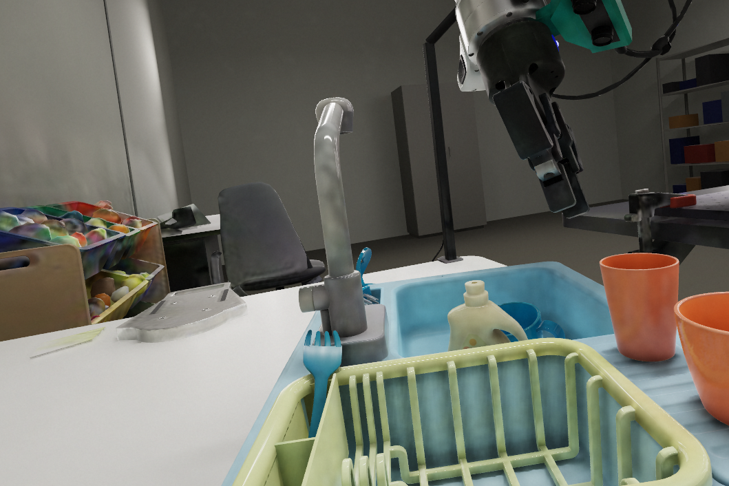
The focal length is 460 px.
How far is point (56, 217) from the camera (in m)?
1.42
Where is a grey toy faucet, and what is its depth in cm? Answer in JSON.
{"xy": [342, 290], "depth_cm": 30.9}
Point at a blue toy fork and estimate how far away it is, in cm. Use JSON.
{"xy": [321, 370], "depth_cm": 27.3}
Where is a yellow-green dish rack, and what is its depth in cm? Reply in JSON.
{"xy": [303, 467], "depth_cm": 21.3}
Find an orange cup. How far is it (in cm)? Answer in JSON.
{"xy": [642, 304], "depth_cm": 24.7}
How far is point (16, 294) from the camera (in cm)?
108.9
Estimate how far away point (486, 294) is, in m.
0.33
